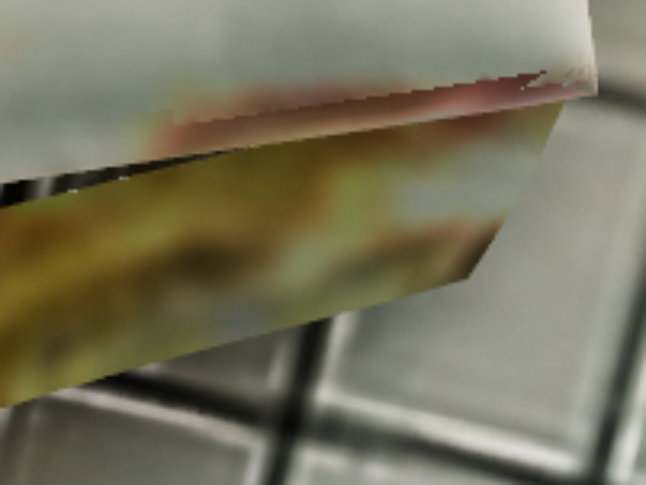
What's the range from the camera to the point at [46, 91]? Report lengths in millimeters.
186

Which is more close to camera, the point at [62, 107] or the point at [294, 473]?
point at [62, 107]

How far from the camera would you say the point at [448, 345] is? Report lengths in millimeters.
237

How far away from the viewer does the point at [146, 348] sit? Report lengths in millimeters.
216

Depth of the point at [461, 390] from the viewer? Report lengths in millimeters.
237

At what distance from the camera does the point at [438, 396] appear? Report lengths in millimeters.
237

